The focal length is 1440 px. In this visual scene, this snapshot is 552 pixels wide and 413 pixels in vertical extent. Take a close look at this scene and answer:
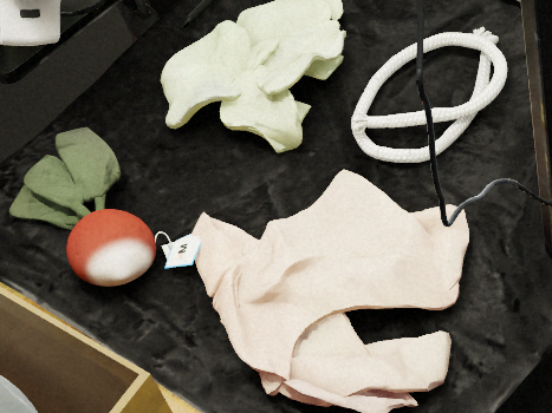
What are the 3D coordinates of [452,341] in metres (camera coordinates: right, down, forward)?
(0.163, 0.126, 1.334)

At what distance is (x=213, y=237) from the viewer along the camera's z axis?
4.670 ft

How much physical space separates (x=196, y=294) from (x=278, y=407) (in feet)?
0.510

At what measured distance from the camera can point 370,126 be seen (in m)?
1.470

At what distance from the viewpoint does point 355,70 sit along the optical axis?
1.538 m

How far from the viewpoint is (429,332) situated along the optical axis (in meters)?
1.343

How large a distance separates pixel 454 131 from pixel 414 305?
216mm

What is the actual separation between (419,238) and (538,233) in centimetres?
11.6

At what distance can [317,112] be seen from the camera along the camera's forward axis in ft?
4.983

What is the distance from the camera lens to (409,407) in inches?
51.39

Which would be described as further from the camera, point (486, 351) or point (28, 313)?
point (486, 351)

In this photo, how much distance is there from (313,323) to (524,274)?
206mm

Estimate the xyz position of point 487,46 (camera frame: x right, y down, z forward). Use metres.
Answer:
(0.218, -0.165, 1.486)

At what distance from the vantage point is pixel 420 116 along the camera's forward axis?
1.455 meters

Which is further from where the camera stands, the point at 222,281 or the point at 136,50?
the point at 136,50

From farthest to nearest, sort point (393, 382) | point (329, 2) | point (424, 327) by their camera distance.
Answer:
point (329, 2) → point (424, 327) → point (393, 382)

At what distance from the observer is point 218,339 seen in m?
1.387
